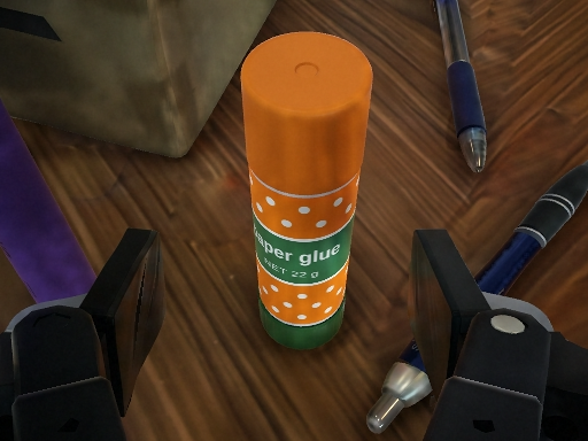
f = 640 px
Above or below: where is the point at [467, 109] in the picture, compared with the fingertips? In the picture, the point at [467, 109] is above the fingertips.
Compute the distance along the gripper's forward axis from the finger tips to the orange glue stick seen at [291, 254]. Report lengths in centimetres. 1.2 cm from the fingertips.
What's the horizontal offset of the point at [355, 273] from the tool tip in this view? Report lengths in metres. For the point at [355, 273]: 0.023 m right.
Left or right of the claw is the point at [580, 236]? Right, that's it.
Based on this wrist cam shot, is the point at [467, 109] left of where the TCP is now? No
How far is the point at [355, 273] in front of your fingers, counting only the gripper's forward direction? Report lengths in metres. About 0.064 m, forward only.
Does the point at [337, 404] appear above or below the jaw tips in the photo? In the photo, the point at [337, 404] is below the jaw tips.
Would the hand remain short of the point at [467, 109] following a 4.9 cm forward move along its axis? Yes
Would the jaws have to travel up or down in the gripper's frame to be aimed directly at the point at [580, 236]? Go down.
